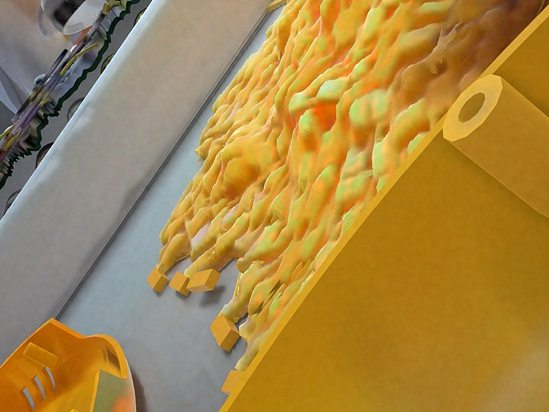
### Is the gap between the camera and pixel <351, 152> smaller than 10 centimeters? True or false?
False

### Tell me the distance from the viewpoint to pixel <125, 22>. (in cm) No need to be exact. Reply in plain English.
I'd say 51 centimeters.

### Give the depth of pixel <17, 341> relative to the camera. (in cm) No need to be exact. Reply in plain English.
Maybe 35 centimeters.

### Determine whether pixel <0, 14> is located at a distance greater than 40 centimeters from the camera. True or false?
True

### What's the spatial distance between pixel <351, 152> and pixel <403, 289>, in cm? No need to be exact. Reply in plain English.
About 10 centimeters.

